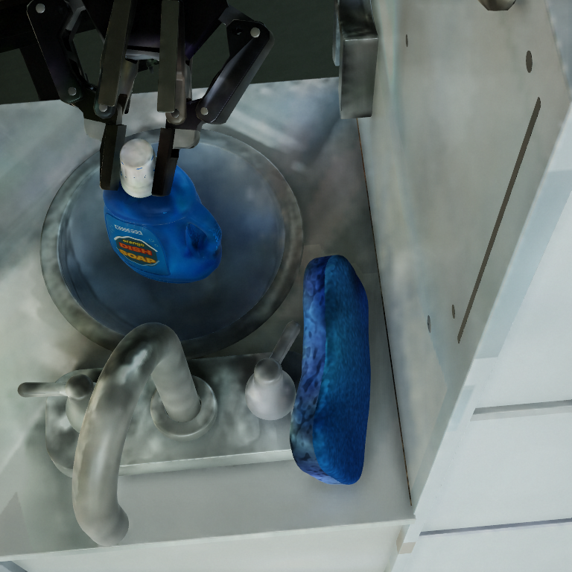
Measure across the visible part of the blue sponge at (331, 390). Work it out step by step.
Actual span ≈ 12.3 cm
Opposite edges: (323, 482), (344, 256)
Span in pixels = √((344 − 323)² + (482 − 256)²) = 227 px
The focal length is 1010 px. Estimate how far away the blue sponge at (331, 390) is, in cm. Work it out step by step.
Distance from the camera = focal length × actual span / span in pixels = 1010 × 12.3 / 227 = 54.7 cm
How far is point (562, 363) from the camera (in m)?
0.38
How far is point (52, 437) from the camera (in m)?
0.56
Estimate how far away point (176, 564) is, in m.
0.67
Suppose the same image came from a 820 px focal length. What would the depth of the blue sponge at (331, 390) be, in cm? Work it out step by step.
Distance from the camera = focal length × actual span / span in pixels = 820 × 12.3 / 227 = 44.4 cm
